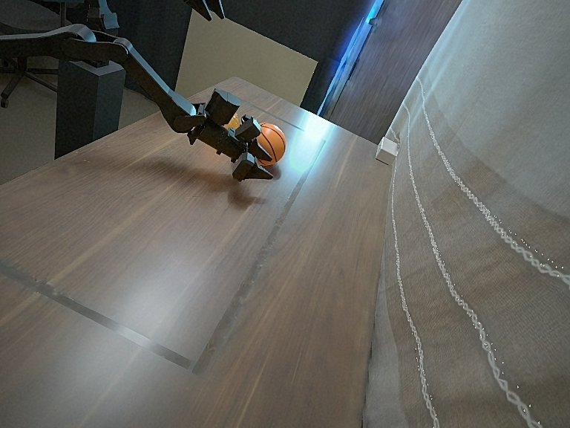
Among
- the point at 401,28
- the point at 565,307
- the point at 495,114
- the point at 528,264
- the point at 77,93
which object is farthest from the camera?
the point at 401,28

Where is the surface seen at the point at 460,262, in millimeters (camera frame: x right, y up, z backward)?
(256, -71, -578)

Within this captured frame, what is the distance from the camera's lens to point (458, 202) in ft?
2.297

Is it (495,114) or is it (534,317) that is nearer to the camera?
(534,317)

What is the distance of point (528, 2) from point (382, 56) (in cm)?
187.4

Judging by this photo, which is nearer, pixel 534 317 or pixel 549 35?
pixel 534 317

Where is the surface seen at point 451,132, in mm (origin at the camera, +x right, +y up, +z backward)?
(376, 183, -894)

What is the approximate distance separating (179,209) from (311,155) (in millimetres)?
586

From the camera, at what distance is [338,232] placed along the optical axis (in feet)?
3.311

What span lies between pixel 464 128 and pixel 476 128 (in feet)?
0.197

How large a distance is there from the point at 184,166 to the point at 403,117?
98.8 cm

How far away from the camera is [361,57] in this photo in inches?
102.38

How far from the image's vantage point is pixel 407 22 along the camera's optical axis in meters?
2.433

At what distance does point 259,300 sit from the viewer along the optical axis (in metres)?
0.732

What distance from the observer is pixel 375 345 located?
0.762m

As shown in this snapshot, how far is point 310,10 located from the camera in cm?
250.5

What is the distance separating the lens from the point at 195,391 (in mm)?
556
